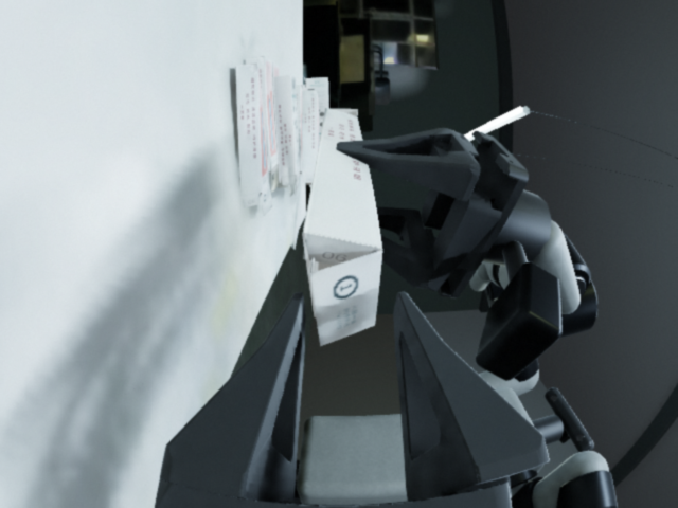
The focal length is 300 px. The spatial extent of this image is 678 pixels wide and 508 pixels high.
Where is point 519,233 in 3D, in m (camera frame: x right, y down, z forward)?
(0.111, -0.013, 0.161)

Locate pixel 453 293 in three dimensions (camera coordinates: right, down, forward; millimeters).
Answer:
(78, 27, 190)

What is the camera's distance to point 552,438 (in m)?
0.390

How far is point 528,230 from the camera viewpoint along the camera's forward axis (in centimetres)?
16.0

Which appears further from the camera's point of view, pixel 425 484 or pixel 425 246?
pixel 425 246

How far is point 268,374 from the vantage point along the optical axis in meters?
0.069

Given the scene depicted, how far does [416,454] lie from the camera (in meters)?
0.086

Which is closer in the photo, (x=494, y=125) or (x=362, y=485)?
(x=362, y=485)

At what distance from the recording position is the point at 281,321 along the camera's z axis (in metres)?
0.092

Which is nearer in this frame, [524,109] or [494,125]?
[524,109]

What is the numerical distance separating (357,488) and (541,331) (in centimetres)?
40.7

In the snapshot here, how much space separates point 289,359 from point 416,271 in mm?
117

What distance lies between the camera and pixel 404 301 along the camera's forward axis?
0.341ft

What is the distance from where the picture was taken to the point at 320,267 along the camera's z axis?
0.155 metres

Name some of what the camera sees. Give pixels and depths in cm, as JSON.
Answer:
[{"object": "folded box", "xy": [349, 236], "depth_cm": 10.4}]

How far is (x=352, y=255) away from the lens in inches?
4.32

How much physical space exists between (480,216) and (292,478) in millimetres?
151

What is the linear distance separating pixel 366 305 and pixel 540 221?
13.2 centimetres
